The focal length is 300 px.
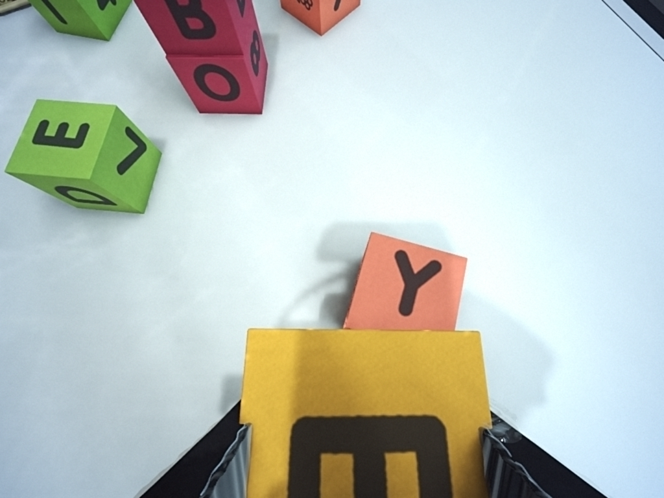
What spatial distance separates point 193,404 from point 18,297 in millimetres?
138

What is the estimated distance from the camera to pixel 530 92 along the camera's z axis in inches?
9.28

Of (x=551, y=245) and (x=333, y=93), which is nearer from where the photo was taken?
(x=551, y=245)

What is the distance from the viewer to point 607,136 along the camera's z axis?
224 millimetres

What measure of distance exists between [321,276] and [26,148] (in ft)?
0.603

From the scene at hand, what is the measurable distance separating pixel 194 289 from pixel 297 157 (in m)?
0.117

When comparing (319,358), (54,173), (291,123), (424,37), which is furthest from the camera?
(424,37)

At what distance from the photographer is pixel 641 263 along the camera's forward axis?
0.197 m

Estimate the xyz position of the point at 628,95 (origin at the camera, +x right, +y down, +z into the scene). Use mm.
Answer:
(229, -119, 234)

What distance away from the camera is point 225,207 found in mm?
212

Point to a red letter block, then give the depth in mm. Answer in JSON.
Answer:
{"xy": [210, 87], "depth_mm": 210}

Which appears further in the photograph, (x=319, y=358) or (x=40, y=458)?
(x=40, y=458)

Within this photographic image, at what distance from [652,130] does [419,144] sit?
6.81 inches

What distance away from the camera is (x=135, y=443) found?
17.2cm

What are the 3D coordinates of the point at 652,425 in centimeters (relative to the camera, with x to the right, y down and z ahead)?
(18.1, 10.0, 17.1)

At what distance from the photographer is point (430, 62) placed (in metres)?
0.246

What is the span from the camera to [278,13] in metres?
0.263

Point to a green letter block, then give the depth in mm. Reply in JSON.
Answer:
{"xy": [87, 159], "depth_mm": 168}

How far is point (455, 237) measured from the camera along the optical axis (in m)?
0.204
